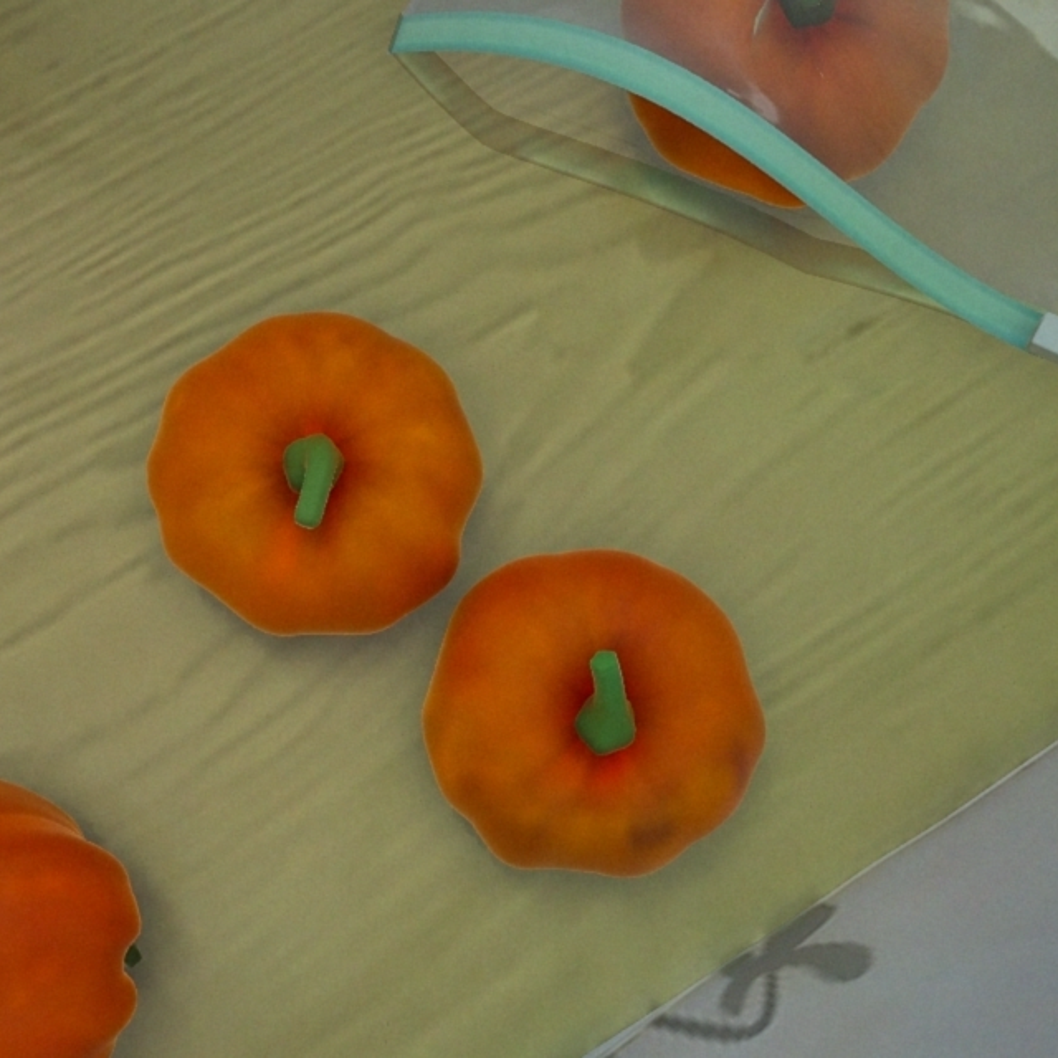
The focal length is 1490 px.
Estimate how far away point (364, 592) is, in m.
0.354
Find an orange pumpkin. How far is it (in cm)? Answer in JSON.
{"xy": [577, 741], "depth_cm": 34.9}
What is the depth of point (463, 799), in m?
0.357
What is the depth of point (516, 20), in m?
0.369
